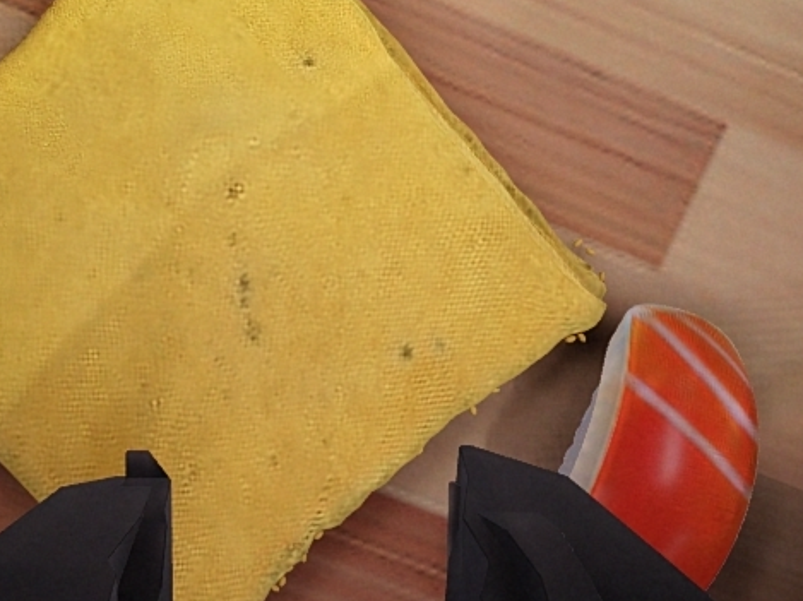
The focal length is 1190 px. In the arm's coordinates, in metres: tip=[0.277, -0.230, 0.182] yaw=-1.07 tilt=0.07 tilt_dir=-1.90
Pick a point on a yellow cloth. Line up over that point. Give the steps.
Yellow cloth: at (220, 172)
Spot straight below the gripper: (275, 348)
Gap right in the picture: about -0.010 m
Gap up in the picture: about 0.032 m
Picture right, in the arm's axes = (cos(yaw), sin(yaw)) = (cos(-1.07), sin(-1.07)) = (0.480, -0.877)
Picture up, in the arm's axes = (-sin(yaw), cos(yaw)) = (0.877, 0.480)
Move = gap right * picture right + gap up * picture up = -0.010 * (0.480, -0.877) + 0.032 * (0.877, 0.480) = (0.023, 0.024) m
Goal = tip + move = (0.277, -0.230) + (0.023, 0.024) = (0.300, -0.206) m
Distance to move = sqrt(0.023^2 + 0.024^2) = 0.033 m
Already lined up (within 0.02 m)? 0.033 >= 0.02, so no
